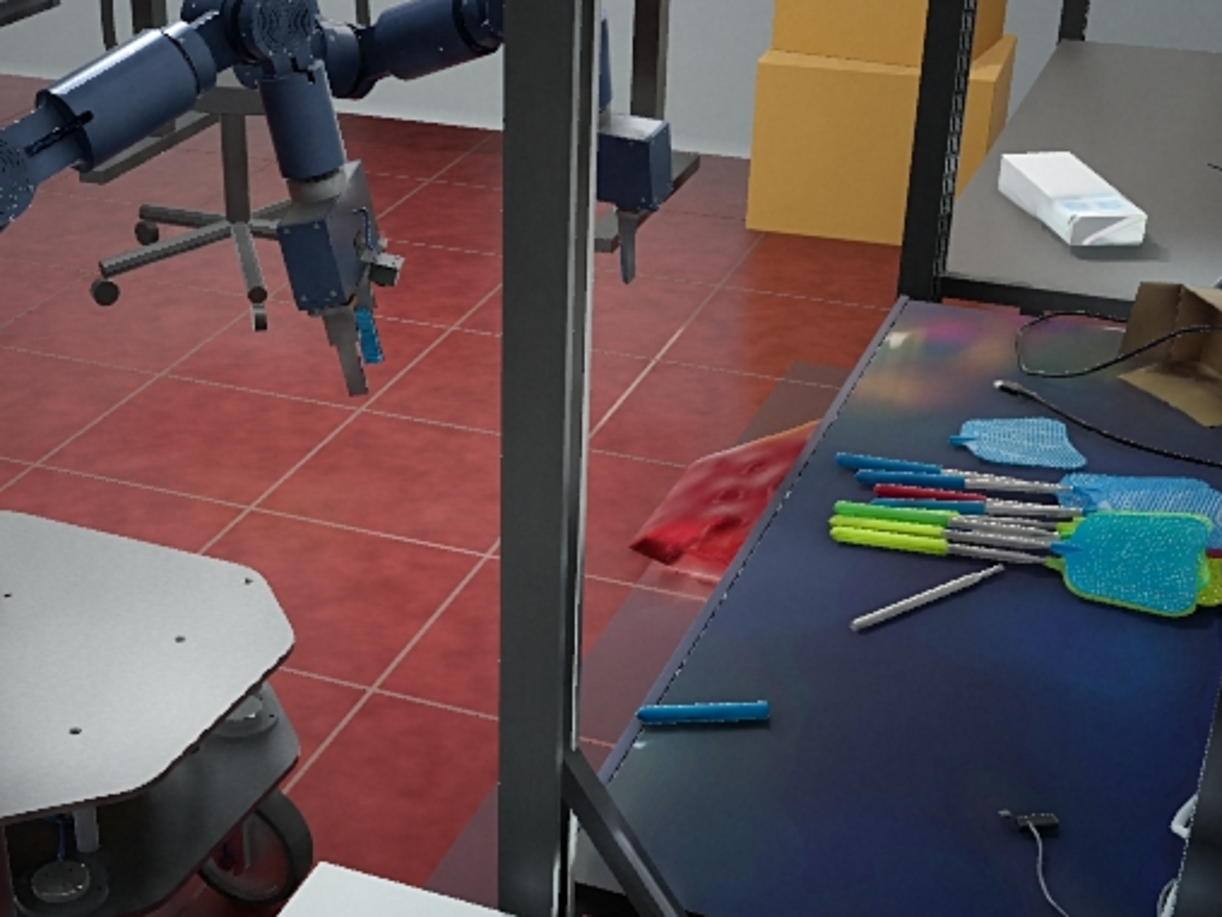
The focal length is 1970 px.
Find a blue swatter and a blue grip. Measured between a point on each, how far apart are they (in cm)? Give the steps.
Blue swatter: at (1155, 504), depth ≈ 166.2 cm
Blue grip: at (672, 716), depth ≈ 141.9 cm
Gap in the image plane ≈ 46.8 cm
Depth gap = 166.2 - 141.9 = 24.3 cm
Straight-line distance = sqrt(gap in the image plane^2 + depth gap^2) = sqrt(46.8^2 + 24.3^2) = 52.7 cm
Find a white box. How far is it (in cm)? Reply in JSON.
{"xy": [1040, 191], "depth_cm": 232.2}
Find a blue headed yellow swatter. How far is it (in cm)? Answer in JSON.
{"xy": [1071, 554], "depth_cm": 159.4}
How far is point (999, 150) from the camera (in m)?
2.604
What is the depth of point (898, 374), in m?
1.970
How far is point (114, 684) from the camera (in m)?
2.038
